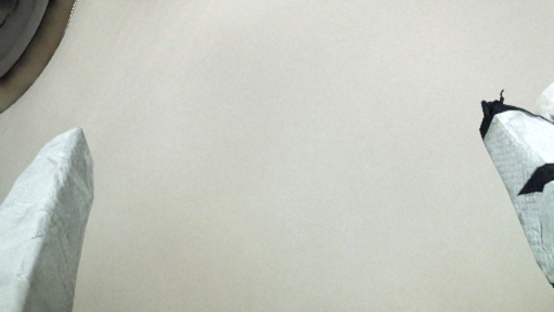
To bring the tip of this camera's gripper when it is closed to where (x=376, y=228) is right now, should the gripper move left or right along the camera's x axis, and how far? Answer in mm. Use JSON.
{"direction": "right", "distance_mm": 61}

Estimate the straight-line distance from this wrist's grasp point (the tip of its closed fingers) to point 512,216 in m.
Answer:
0.22

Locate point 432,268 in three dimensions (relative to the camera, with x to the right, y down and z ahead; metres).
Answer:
(0.097, 0.070, 0.302)

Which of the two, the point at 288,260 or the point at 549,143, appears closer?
the point at 549,143

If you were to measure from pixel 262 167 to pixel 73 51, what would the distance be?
24.7cm

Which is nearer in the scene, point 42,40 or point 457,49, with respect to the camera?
point 457,49

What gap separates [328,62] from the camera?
0.36 meters

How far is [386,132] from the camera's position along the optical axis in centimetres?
33.1

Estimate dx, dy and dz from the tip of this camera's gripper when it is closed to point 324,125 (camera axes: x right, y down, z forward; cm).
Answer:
(2.9, -1.5, 22.7)

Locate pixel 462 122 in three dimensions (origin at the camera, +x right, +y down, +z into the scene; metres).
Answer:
(0.119, -0.021, 0.312)

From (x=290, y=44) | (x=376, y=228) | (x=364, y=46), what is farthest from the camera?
(x=290, y=44)

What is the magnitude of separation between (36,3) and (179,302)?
342 millimetres

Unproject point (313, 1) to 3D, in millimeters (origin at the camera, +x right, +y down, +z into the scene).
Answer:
(28, -120, 377)

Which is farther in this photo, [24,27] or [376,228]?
[24,27]

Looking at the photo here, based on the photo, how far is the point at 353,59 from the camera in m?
0.35

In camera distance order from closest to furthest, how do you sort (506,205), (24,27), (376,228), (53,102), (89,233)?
1. (506,205)
2. (376,228)
3. (89,233)
4. (53,102)
5. (24,27)

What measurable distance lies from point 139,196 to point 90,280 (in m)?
0.08

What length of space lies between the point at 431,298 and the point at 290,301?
94 mm

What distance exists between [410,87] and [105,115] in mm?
271

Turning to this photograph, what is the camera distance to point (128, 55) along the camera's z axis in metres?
0.45

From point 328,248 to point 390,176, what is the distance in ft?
0.21

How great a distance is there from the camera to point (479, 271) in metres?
0.29

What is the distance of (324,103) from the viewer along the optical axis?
355 mm

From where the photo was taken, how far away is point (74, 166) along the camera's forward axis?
10.4 centimetres

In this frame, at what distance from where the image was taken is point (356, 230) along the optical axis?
32.6cm

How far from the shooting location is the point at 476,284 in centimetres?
29.0

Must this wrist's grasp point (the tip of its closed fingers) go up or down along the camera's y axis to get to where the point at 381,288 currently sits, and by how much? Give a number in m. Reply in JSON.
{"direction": "down", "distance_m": 0.093}
